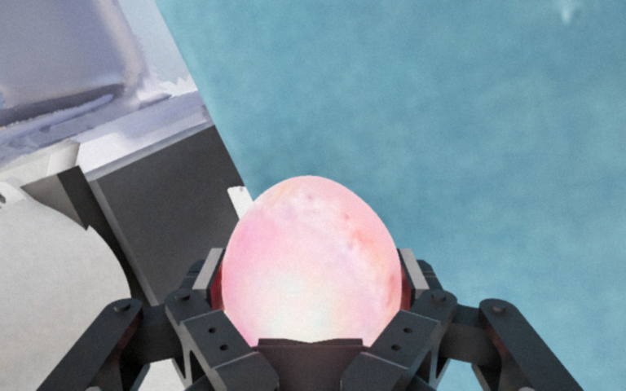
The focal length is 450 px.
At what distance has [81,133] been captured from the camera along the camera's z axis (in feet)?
1.578

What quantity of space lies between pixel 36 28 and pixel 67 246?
195mm

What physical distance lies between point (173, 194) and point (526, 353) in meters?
0.373

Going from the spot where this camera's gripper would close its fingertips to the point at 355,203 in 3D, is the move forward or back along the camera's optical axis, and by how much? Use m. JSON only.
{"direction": "back", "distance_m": 0.028}

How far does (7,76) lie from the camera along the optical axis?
1.172ft

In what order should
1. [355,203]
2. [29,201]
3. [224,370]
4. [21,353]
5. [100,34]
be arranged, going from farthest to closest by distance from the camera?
1. [100,34]
2. [29,201]
3. [21,353]
4. [355,203]
5. [224,370]

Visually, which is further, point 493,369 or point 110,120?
point 110,120

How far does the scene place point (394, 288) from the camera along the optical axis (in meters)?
0.170

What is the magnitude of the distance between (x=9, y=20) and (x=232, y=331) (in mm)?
378

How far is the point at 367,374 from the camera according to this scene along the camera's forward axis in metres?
0.107

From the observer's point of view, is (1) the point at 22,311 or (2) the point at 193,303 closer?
(2) the point at 193,303

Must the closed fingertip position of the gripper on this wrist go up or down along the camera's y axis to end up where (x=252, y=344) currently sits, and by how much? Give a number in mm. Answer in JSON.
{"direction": "down", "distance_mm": 26}

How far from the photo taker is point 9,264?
0.317 meters

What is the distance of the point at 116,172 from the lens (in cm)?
38.4

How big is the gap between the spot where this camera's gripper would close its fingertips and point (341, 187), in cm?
4.3

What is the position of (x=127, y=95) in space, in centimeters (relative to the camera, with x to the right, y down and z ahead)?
(-19.8, -10.7, 48.3)

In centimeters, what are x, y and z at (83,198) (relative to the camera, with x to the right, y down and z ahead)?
(-18.3, 0.2, 36.2)

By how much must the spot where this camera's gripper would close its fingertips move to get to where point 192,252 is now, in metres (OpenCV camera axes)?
(-0.118, 0.025, 0.247)

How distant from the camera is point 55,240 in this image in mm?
343

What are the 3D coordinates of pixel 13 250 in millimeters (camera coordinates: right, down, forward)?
(-215, 39, 325)

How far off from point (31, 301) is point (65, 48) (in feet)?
0.761

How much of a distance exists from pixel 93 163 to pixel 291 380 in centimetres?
83.2

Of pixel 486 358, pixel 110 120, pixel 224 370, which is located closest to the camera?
pixel 224 370

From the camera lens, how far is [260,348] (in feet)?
0.426

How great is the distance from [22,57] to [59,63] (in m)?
0.033

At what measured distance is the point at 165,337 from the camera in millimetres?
150

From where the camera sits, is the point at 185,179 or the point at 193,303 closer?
the point at 193,303
